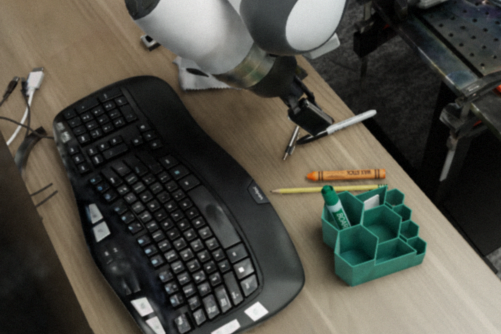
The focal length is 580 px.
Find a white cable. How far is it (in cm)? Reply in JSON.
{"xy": [33, 79], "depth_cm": 100.5}
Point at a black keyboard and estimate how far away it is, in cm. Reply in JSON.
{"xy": [168, 253], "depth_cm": 80.0}
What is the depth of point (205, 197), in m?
0.847
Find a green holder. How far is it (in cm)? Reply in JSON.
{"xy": [382, 226], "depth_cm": 84.1}
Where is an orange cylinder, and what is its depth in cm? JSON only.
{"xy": [354, 175], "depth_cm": 86.8}
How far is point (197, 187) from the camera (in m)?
0.858
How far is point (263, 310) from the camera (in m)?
0.772
